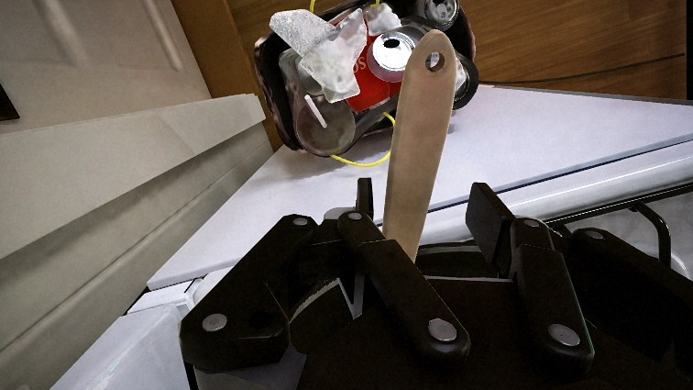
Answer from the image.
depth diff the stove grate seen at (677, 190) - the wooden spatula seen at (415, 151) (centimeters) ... 11
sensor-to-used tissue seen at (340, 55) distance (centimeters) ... 42
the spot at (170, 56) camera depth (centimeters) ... 93
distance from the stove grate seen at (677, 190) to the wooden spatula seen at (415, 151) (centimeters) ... 24
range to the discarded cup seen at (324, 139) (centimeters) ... 50
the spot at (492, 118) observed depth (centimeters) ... 53
